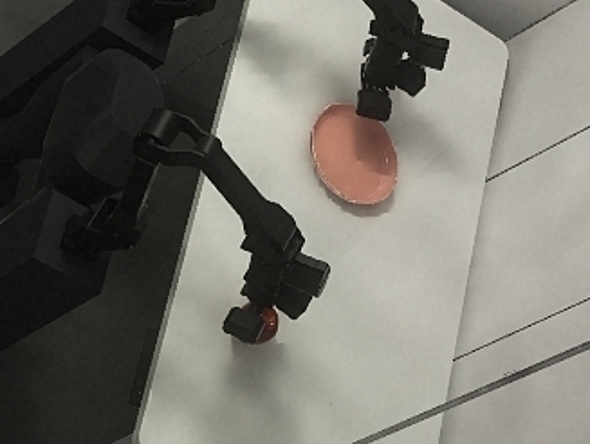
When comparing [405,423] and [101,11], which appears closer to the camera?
[405,423]

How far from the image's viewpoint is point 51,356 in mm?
4810

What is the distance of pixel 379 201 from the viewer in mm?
4411

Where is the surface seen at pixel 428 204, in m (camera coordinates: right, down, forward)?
(0.253, -0.032, 4.523)

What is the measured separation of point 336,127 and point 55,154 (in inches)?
21.76

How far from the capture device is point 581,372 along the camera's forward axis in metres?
4.087

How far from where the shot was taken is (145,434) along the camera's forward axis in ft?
12.953

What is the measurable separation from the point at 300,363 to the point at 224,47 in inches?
42.52

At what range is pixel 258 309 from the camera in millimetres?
4010

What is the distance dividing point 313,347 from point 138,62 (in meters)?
0.599

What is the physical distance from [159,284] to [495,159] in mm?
815

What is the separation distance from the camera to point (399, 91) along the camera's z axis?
4579mm

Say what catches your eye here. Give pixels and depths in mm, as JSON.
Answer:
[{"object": "pink plate", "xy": [343, 168], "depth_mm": 4415}]

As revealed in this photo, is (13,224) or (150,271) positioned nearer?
(13,224)

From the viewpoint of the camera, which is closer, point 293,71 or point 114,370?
point 293,71

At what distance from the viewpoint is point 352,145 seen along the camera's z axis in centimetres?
444.9

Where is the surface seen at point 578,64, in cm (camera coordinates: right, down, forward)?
(54.6, -30.4, 459.9)

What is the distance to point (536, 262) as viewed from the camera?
171.34 inches
